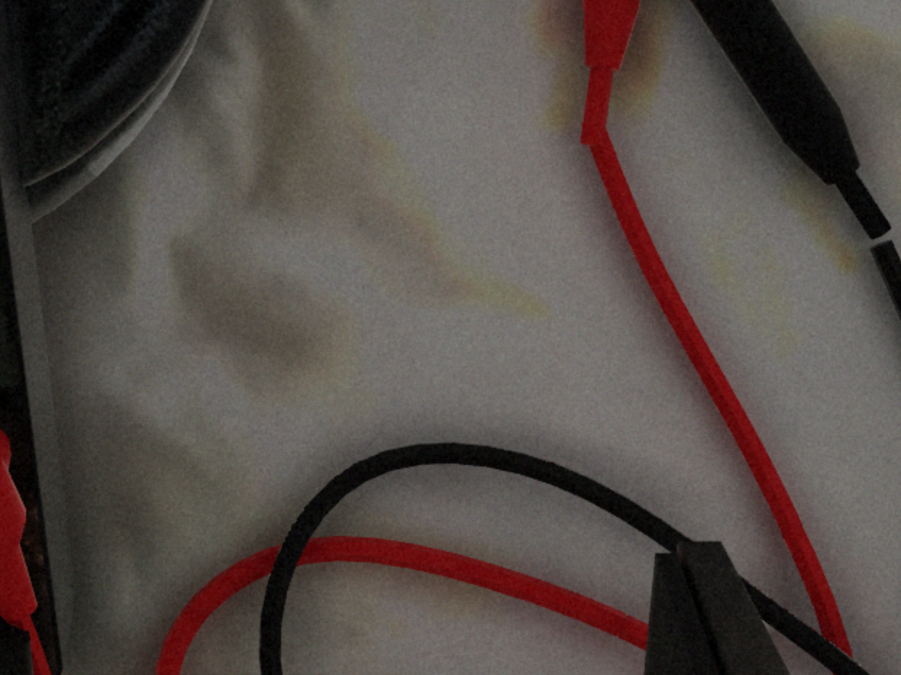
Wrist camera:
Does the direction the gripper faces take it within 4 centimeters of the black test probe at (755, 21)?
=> no
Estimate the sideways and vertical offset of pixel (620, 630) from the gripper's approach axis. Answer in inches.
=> To center pixel (620, 630) on the tool axis, the gripper moves 2.2 inches right and 2.1 inches down.
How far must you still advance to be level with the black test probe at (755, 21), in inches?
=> It's 4.4 inches.
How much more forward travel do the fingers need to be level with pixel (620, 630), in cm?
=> It's 8.0 centimeters.
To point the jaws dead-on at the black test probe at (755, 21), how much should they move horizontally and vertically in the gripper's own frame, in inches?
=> The gripper should go 2.9 inches right and 1.3 inches up.
